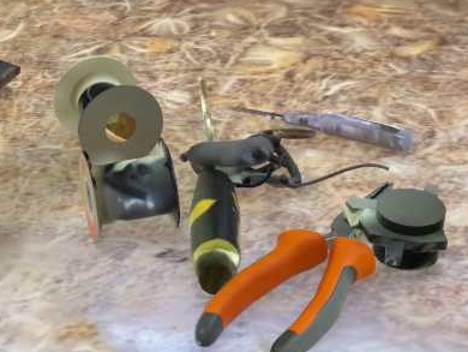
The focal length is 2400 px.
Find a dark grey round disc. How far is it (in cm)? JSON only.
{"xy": [406, 238], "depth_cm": 125.5}
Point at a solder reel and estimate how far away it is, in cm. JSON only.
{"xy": [155, 180], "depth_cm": 131.1}
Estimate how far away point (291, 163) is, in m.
1.38
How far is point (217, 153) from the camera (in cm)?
134.9
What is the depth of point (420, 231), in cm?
125.6
